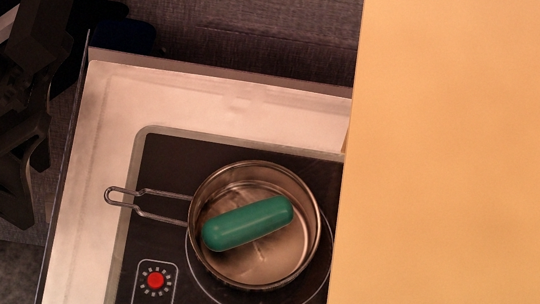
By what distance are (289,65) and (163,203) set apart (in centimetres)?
23.8

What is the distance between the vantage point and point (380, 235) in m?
0.782

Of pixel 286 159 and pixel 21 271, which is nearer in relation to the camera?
pixel 286 159

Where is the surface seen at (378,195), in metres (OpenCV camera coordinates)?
(0.051, 0.020, 0.791)

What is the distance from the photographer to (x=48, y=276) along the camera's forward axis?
121.4 cm

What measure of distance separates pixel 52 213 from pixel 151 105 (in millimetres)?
128

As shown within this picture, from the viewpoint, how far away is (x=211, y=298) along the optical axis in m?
1.214

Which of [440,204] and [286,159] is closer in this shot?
[440,204]

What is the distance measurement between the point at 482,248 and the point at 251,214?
44.3 cm

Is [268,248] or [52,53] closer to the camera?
[52,53]

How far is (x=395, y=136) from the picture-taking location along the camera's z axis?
2.637ft

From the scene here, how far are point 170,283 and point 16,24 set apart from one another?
21.9 centimetres

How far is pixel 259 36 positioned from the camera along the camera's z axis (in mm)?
1391

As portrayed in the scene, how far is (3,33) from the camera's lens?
1157mm

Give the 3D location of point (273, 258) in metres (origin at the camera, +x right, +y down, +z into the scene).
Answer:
(0.003, 0.078, 1.230)

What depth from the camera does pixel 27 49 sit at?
44.04 inches

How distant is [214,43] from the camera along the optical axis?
141.0cm
